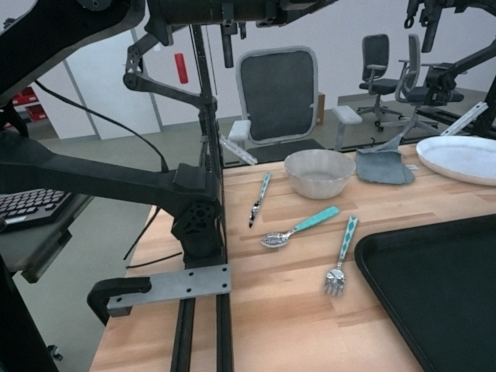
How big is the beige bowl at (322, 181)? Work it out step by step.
Real size ≈ 14.3 cm
Edges: (287, 174), (352, 174)
Size in pixels = 352 − 287 = 65 px
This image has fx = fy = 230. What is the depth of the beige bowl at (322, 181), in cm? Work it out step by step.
Depth = focal length × real size / size in pixels = 230 × 14.3 / 65 = 50.6 cm
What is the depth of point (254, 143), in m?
1.539
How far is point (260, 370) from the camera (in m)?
0.286
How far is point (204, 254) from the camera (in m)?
0.384
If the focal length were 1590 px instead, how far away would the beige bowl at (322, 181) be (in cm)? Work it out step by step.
Depth = focal length × real size / size in pixels = 1590 × 14.3 / 65 = 349.8 cm
